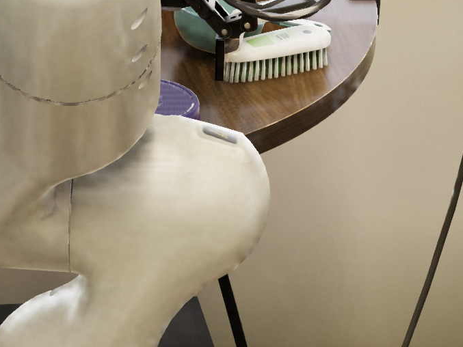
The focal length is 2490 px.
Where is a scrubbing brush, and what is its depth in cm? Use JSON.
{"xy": [252, 51], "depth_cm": 213.7}
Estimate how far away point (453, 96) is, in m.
3.173
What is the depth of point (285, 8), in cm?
214.2
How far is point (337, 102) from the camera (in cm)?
215.5
